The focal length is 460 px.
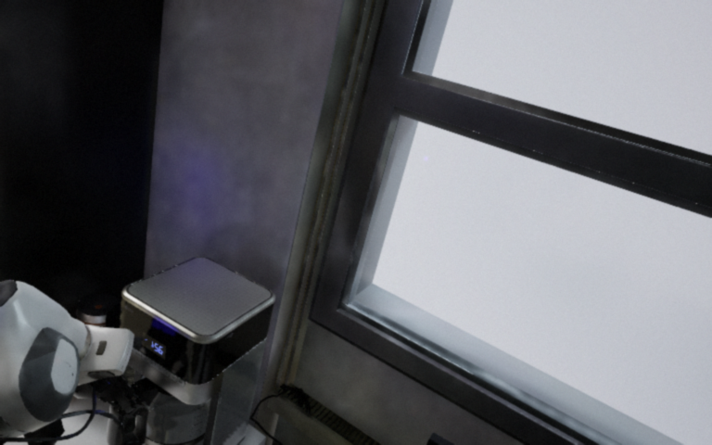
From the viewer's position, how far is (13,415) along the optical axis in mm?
499

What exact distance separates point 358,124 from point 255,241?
1.072 feet

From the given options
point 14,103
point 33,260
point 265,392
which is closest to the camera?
point 14,103

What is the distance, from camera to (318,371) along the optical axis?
3.645 feet

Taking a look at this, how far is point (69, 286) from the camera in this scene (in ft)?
3.336

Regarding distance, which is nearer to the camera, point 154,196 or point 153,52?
point 153,52

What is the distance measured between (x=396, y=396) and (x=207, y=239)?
0.551 metres

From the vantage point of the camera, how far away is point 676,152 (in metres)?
0.666

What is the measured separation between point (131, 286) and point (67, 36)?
46.1 centimetres

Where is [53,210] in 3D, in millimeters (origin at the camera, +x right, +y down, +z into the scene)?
(-605, -23, 916)

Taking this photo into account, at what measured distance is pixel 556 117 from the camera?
733mm

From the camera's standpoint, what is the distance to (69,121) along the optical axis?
2.871ft

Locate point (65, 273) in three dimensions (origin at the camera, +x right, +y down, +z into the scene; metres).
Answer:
(-0.630, 0.112, 0.994)

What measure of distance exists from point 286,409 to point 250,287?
400 millimetres

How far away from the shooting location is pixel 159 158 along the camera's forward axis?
106.5 centimetres

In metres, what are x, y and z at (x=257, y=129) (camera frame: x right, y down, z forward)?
(-0.194, -0.183, 0.903)

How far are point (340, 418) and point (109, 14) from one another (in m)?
0.978

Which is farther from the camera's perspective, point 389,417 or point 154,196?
point 154,196

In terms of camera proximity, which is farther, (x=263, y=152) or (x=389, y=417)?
(x=389, y=417)

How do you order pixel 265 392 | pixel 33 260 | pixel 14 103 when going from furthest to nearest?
1. pixel 265 392
2. pixel 33 260
3. pixel 14 103

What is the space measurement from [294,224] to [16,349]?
0.490m

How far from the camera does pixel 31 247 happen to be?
90.6 cm

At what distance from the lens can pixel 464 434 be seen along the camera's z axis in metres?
0.947
